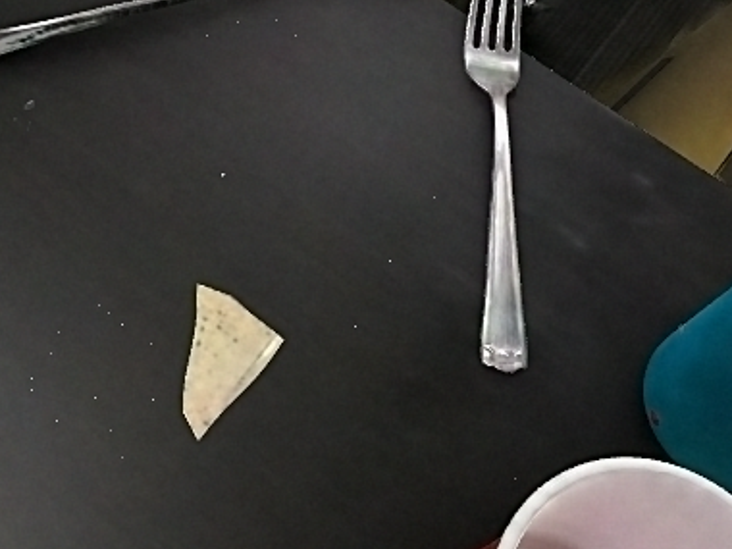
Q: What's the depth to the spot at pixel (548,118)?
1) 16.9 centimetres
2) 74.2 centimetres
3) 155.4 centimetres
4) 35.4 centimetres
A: 4) 35.4 centimetres
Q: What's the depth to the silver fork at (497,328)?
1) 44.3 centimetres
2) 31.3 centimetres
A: 2) 31.3 centimetres
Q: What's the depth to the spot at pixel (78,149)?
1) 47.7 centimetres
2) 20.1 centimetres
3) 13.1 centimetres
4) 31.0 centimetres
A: 4) 31.0 centimetres
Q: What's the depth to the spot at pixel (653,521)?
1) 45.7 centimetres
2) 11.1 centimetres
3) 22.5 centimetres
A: 3) 22.5 centimetres
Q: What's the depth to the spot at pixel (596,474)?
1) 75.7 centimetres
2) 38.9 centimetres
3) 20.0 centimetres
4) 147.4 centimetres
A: 3) 20.0 centimetres
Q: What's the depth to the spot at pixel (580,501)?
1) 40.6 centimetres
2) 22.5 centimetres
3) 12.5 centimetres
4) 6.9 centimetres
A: 2) 22.5 centimetres
